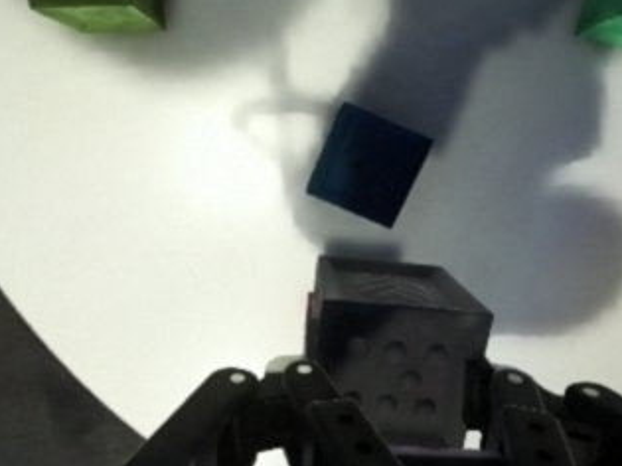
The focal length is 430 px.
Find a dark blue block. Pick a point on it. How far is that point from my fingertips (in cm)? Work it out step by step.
Where the fingertips would meet: pixel (380, 341), depth ≈ 17.2 cm
Dark blue block: pixel (380, 180), depth ≈ 24.6 cm
Ahead = object depth - fingertip depth = 24.6 - 17.2 = 7.4 cm
Right of the fingertips ≈ 1.2 cm
Down from the fingertips ≈ -7.8 cm
Straight-line distance = √(ahead² + right² + down²) = √(7.4² + 1.2² + (-7.8)²) = 10.8 cm
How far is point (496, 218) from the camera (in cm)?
30.3
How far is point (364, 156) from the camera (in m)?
0.243
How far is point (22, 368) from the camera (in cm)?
117.6
